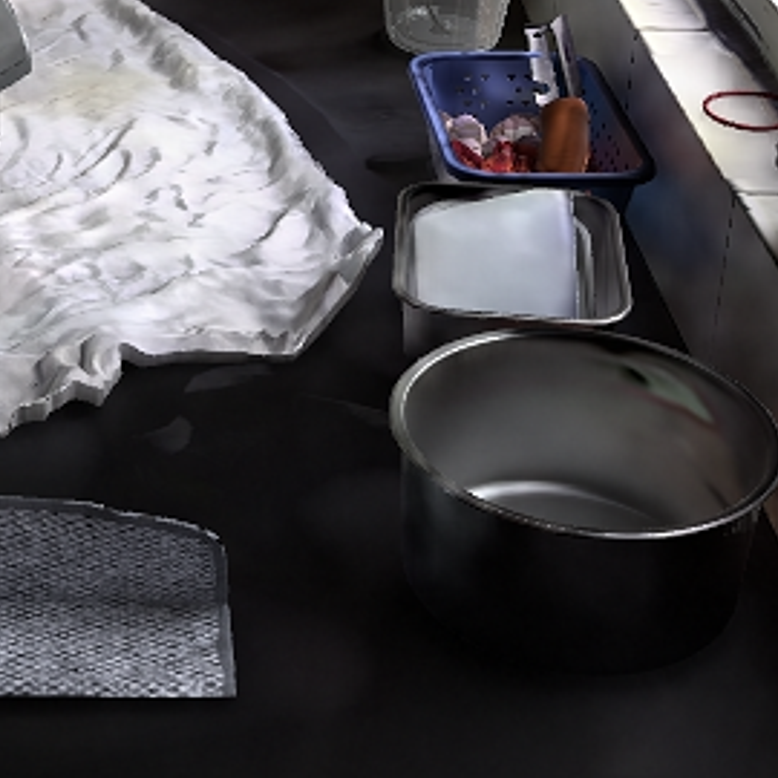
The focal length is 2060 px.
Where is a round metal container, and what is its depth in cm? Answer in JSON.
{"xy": [655, 453], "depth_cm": 81.7}
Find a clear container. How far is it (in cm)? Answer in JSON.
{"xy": [450, 4], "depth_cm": 124.0}
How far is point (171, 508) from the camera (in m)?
0.821
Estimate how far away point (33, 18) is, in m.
1.300
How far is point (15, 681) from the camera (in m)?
0.713
